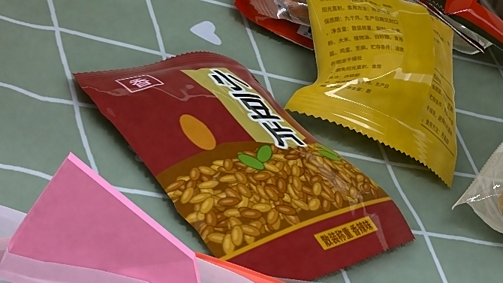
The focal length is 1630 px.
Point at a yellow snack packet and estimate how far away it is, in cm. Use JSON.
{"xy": [397, 65], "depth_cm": 72.3}
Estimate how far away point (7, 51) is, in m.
0.661
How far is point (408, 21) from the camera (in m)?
0.742
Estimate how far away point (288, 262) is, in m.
0.636
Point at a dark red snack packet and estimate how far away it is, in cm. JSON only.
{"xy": [311, 207], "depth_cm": 66.1}
